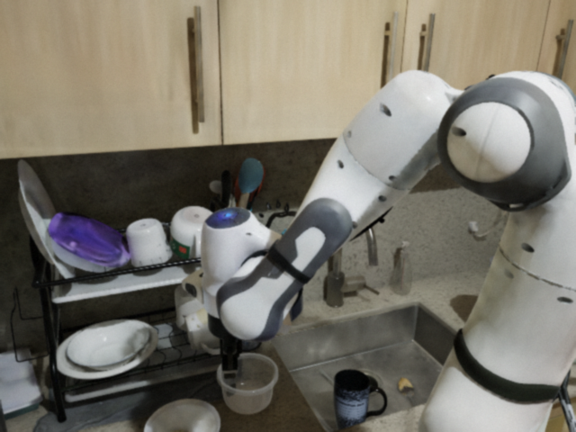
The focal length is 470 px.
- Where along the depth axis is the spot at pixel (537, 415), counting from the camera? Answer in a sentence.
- It's 0.481 m away.
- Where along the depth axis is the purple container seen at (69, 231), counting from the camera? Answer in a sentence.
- It's 0.979 m away.
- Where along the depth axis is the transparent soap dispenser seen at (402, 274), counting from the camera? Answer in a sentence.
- It's 1.515 m away.
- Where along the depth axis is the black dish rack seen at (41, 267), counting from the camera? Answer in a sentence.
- It's 0.936 m away.
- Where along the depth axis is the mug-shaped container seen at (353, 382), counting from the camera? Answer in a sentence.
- It's 1.198 m away.
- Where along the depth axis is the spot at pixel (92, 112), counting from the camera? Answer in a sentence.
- It's 0.820 m away.
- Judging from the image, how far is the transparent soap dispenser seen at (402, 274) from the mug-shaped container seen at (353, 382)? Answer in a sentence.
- The distance is about 0.444 m.
